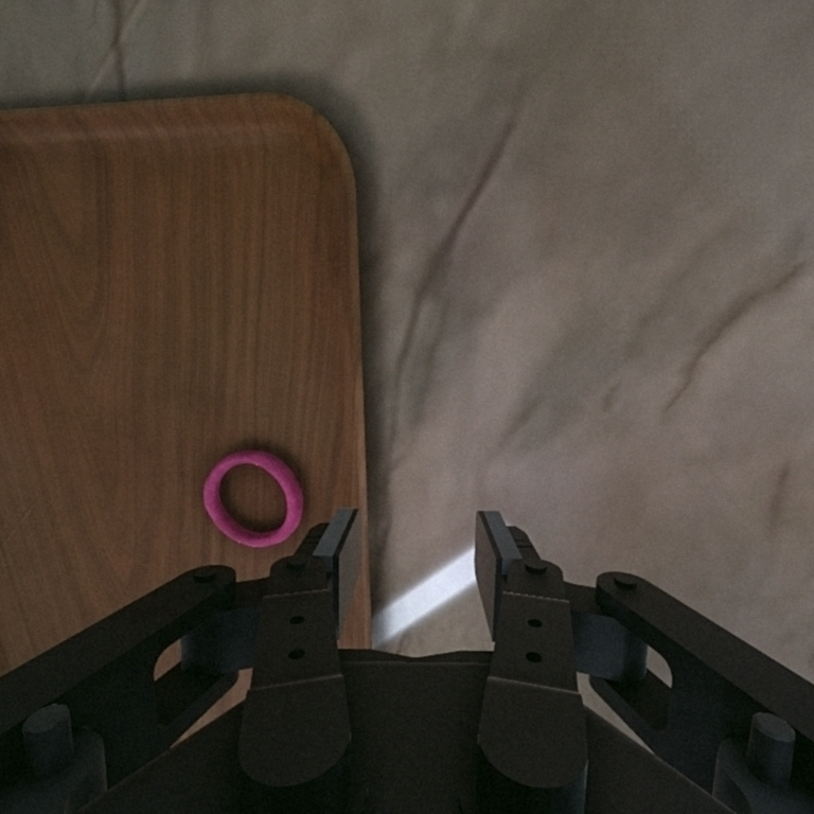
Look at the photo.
> how far left-right is the pink ring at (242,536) relative to the hand
Left: 7.2 cm.
> What left-right and up-down translation of the end effector aligns it with the point at (813,393), leaving depth alone?
Right: 12.9 cm and up: 4.6 cm.
> What's the planar correction from the current tool axis to the point at (120,158)?
Left: 10.9 cm and up: 12.9 cm.
> pointing line of jaws within 4 cm of the point at (392,560)
Yes.
